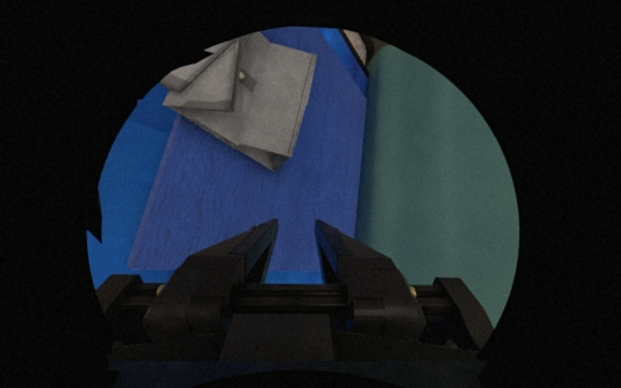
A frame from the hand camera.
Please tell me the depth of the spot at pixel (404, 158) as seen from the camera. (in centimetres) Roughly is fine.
62

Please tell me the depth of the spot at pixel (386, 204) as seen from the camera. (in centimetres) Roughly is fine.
62

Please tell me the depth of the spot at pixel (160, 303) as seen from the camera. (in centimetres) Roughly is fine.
7

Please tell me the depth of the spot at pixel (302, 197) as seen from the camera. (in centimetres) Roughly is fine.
39

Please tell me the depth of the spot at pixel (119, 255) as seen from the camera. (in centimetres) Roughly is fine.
24

